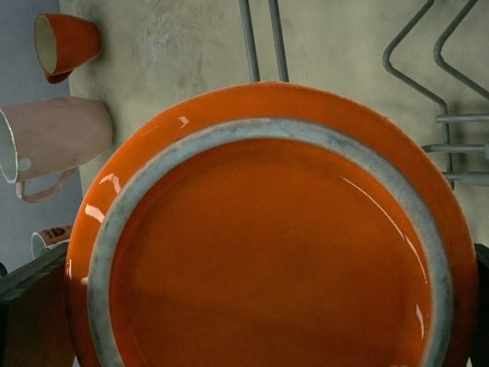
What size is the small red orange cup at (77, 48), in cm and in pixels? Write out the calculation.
Physical size ~ 7.4 cm
Edges: (35, 48), (101, 48)
Apparent size = 101 - 35 = 66 px
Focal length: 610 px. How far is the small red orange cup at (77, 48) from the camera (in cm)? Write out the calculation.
Distance = focal length * physical size / apparent size = 610 * 7.4 / 66 = 68.4 cm
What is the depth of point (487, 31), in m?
0.304
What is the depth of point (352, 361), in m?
0.119
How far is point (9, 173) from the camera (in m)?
0.666
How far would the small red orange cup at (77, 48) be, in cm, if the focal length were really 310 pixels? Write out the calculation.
Distance = focal length * physical size / apparent size = 310 * 7.4 / 66 = 34.8 cm
